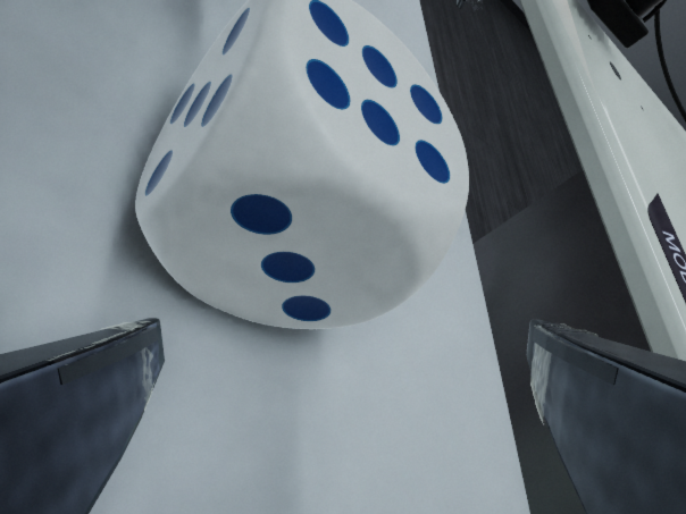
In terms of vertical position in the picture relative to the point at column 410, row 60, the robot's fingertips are further down.
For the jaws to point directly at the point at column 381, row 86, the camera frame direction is up.
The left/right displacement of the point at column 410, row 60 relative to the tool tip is 2.0 centimetres right.
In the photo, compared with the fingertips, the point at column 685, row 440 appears lower.
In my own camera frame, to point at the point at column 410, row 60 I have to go up.
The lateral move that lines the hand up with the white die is 0.6 centimetres left.
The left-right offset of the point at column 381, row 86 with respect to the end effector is 0.9 centimetres right.
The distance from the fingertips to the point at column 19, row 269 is 9.4 centimetres.
